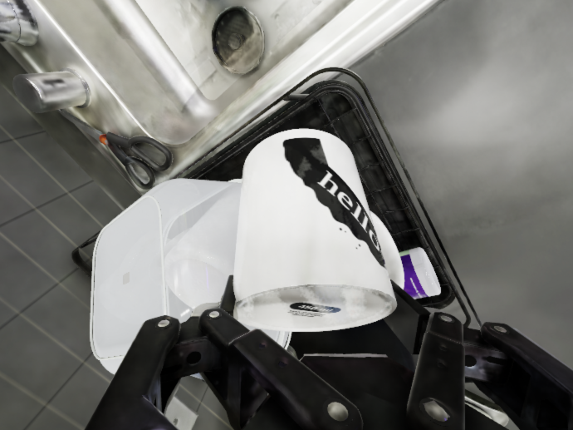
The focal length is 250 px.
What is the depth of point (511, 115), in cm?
22.5
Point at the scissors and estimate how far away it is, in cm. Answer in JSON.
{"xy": [126, 161], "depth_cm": 36.4}
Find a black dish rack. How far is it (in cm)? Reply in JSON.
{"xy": [352, 96], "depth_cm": 18.0}
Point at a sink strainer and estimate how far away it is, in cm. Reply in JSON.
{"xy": [232, 37], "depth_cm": 35.0}
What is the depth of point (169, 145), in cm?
34.3
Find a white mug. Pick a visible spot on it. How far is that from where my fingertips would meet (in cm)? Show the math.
Where the fingertips would meet: at (306, 284), depth ≈ 16.4 cm
White mug: at (323, 282), depth ≈ 10.1 cm
Ahead = object depth - fingertip depth = 10.1 - 16.4 = -6.3 cm
Right of the fingertips ≈ -0.2 cm
Down from the fingertips ≈ -1.8 cm
Distance = sqrt(ahead^2 + right^2 + down^2) = sqrt((-6.3)^2 + (-0.2)^2 + (-1.8)^2) = 6.6 cm
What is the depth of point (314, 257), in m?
0.108
